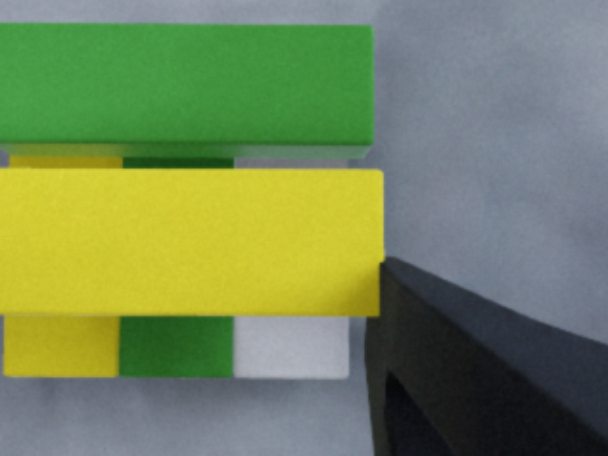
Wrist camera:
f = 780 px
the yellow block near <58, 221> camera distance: 8.4 centimetres
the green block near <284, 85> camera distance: 10.4 centimetres
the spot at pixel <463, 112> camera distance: 14.8 centimetres
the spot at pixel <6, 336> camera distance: 10.8 centimetres
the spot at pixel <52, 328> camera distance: 10.9 centimetres
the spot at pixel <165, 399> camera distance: 13.9 centimetres
